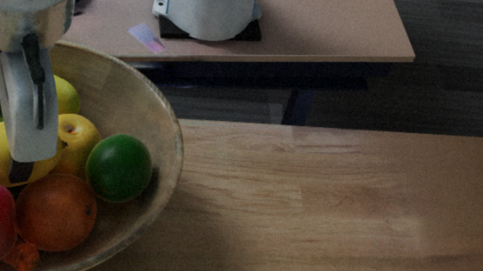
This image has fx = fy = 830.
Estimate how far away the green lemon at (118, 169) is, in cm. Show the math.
True size ~ 7.0 cm
Endpoints: (118, 134), (118, 202)
Size in the image = 202 - 134 = 68 px
Depth = focal length * true size / size in the image = 830 * 7.0 / 68 = 85.4 cm
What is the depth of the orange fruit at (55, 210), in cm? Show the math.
True size ~ 7.6 cm
Endpoints: (55, 173), (55, 251)
Size in the image = 251 - 173 = 78 px
Depth = focal length * true size / size in the image = 830 * 7.6 / 78 = 80.9 cm
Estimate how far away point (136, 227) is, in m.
0.80
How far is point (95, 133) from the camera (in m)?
0.88
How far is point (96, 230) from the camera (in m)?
0.86
